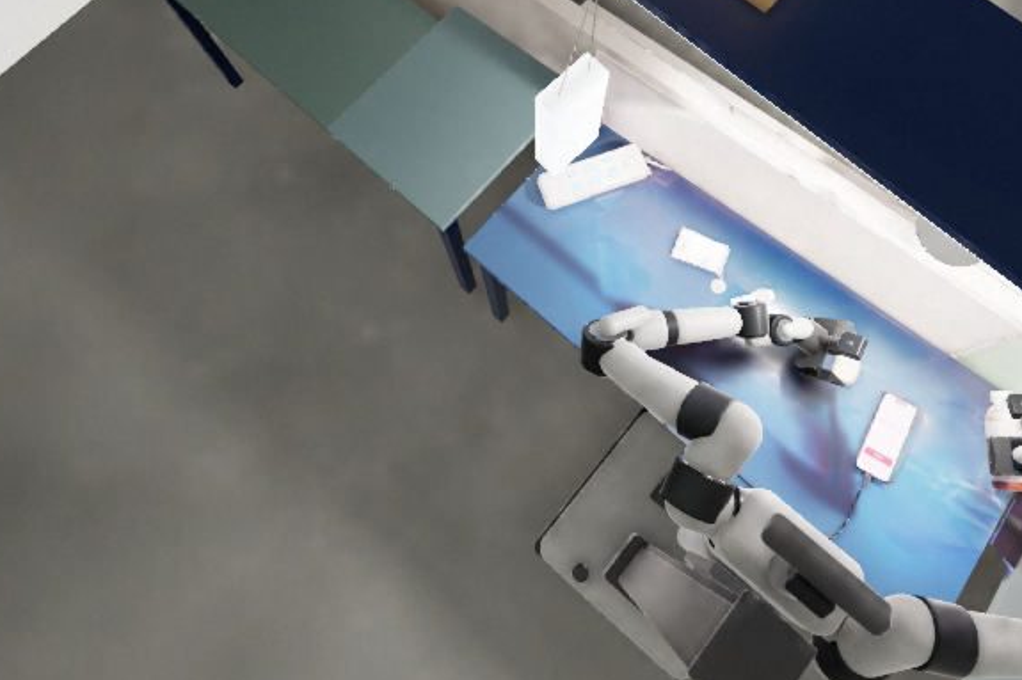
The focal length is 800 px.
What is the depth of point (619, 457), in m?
2.051
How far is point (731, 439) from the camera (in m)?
1.132
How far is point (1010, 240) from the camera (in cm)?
98.0
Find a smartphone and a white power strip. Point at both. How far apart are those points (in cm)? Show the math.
Smartphone: pixel (877, 462), depth: about 150.8 cm
White power strip: pixel (585, 171), depth: about 165.3 cm
Gap in the image plane: about 78.4 cm
Depth gap = 165.3 - 150.8 = 14.5 cm
Total distance = sqrt(gap in the image plane^2 + depth gap^2) = sqrt(78.4^2 + 14.5^2) = 79.7 cm
